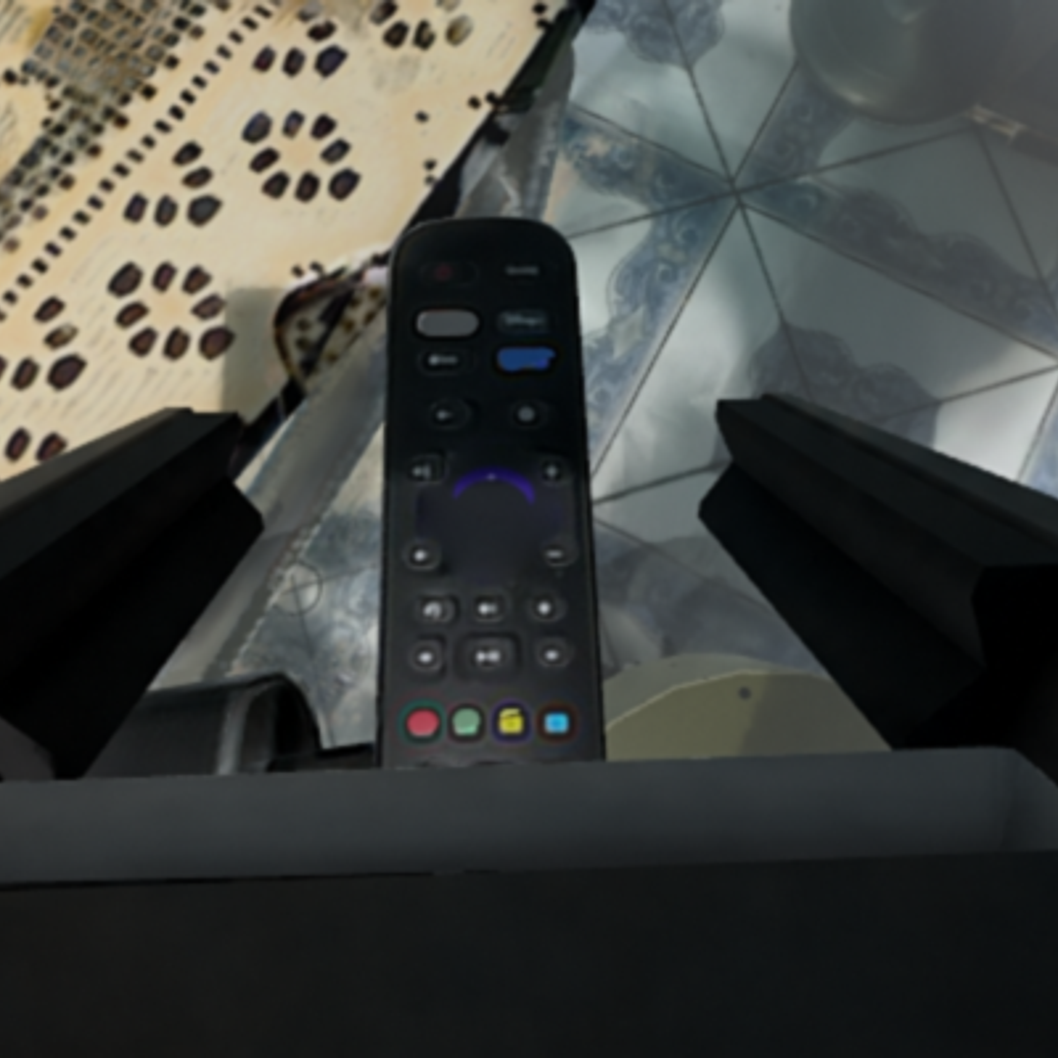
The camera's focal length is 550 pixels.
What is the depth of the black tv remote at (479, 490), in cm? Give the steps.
Actual span: about 4.9 cm
Edges: (381, 494), (590, 486)
Apparent span = sqrt((590 - 381)^2 + (494 - 486)^2) = 209 px
Depth = focal length * actual span / apparent span = 550 * 4.9 / 209 = 12.9 cm
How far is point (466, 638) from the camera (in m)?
0.123
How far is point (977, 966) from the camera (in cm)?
1.9
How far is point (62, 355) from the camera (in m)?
0.148
